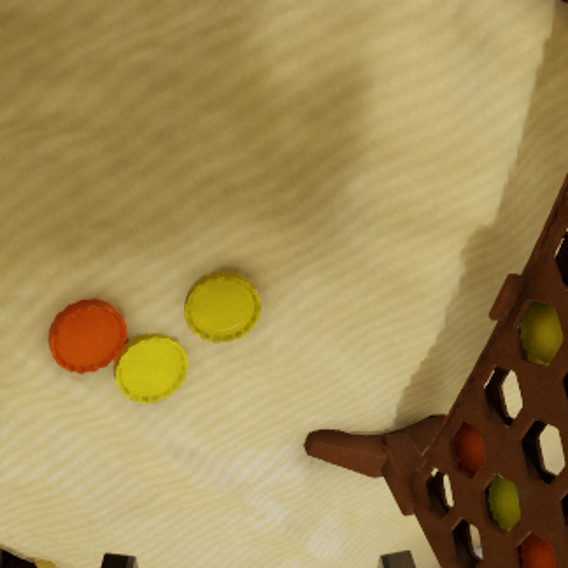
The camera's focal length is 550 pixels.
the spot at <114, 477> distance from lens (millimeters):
254
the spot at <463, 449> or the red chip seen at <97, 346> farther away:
spot at <463, 449>
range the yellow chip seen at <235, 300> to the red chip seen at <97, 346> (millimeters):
59
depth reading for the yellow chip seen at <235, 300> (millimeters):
225
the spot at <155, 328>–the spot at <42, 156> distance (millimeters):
85
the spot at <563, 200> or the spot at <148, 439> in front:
spot at <563, 200>
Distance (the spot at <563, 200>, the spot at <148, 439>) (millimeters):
205
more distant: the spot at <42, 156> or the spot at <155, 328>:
spot at <155, 328>
